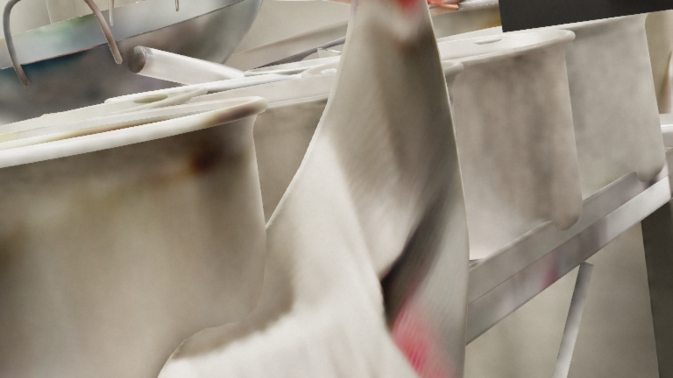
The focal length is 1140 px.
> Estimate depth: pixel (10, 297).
around 34.0cm
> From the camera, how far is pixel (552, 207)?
around 62.5cm
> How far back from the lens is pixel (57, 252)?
around 34.0cm
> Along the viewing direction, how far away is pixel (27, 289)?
around 34.0cm
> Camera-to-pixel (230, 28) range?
around 127.6cm
